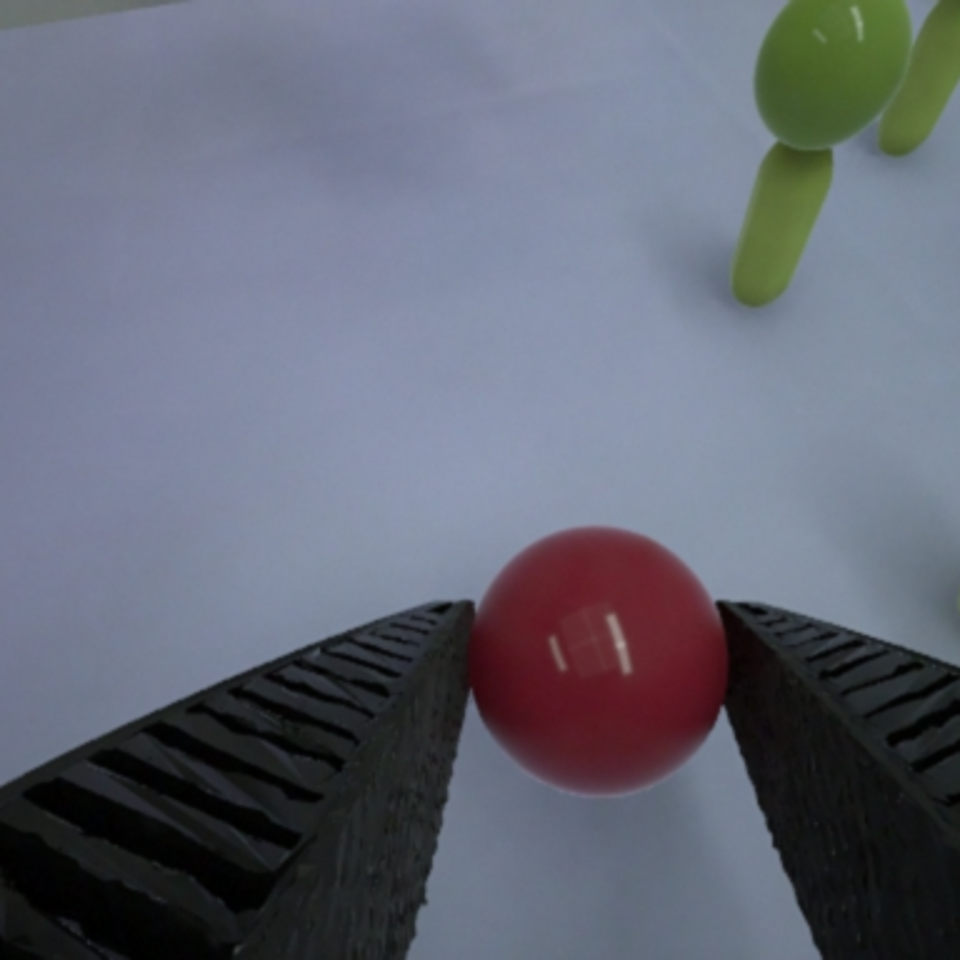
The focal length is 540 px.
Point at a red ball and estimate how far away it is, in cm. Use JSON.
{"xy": [618, 638], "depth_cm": 5.9}
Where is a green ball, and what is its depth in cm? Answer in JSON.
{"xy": [858, 48], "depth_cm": 11.8}
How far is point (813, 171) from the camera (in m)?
0.147
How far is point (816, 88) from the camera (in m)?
0.124
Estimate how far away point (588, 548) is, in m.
0.067
